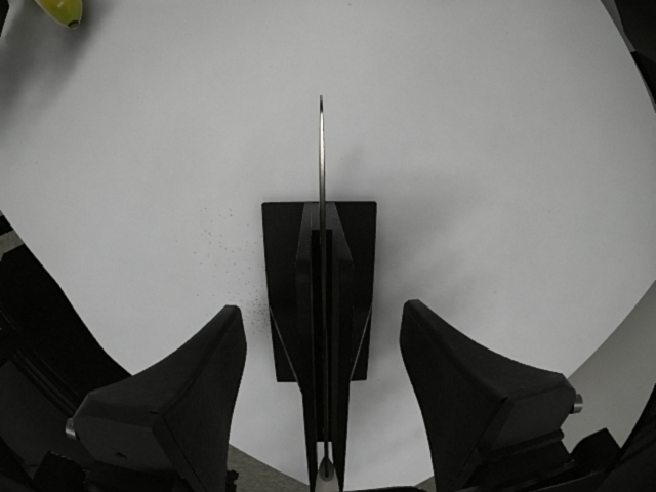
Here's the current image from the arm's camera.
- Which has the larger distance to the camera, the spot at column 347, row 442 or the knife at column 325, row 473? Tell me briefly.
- Probably the spot at column 347, row 442.
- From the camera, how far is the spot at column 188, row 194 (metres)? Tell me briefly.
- Maybe 0.220 meters.
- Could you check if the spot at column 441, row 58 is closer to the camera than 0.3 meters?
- yes
